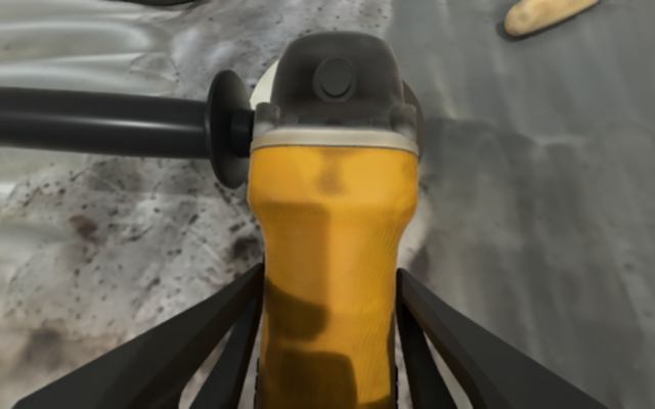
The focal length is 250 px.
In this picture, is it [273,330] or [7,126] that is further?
[7,126]

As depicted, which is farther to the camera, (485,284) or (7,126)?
(485,284)

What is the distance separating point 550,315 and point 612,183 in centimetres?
13.4

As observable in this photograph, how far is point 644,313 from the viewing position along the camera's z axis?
18.8 cm

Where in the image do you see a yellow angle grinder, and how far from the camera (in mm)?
(348,181), 86 mm

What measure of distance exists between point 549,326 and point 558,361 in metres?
0.02

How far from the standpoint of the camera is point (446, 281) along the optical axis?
198mm

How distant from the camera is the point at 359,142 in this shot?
8.8cm

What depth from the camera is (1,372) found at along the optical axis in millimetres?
185

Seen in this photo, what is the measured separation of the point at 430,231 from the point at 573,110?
0.19 m

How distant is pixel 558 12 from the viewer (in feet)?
0.82

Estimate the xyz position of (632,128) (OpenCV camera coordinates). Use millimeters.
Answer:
(286, -71, 235)

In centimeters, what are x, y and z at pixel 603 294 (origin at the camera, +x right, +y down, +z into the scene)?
(21.1, 6.9, 19.2)

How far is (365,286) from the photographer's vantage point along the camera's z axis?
0.282 feet

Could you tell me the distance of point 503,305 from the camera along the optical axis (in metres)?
0.19

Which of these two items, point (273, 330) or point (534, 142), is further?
point (534, 142)

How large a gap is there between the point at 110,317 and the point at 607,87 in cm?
49.5

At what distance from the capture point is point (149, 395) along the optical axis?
4.6cm
